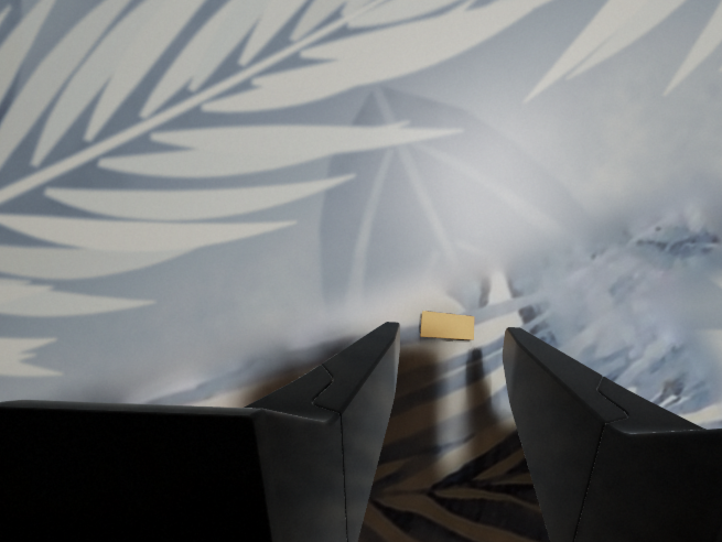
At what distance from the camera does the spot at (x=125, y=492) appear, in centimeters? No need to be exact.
Depth: 4 cm.
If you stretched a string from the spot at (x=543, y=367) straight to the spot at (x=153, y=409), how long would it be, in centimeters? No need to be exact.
approx 7 cm
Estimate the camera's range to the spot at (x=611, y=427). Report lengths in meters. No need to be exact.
Estimated at 0.05 m.
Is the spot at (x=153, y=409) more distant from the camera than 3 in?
No
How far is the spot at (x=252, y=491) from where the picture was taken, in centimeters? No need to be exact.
I'd estimate 4 cm.
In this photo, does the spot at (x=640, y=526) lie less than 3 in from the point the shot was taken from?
Yes
